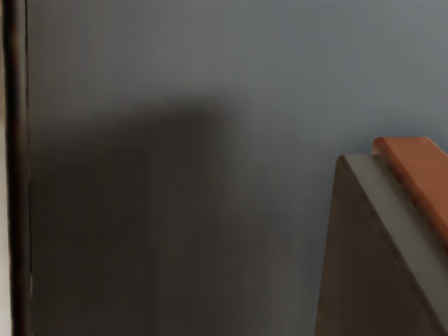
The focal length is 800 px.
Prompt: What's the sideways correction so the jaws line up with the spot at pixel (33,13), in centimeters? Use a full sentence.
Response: The left-right offset of the spot at pixel (33,13) with respect to the end effector is 1.1 centimeters left.

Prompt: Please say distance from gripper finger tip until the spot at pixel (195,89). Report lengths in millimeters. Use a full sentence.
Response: The distance from the fingertips to the spot at pixel (195,89) is 28 millimeters.

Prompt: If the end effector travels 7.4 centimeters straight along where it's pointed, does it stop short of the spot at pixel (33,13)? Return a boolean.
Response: False

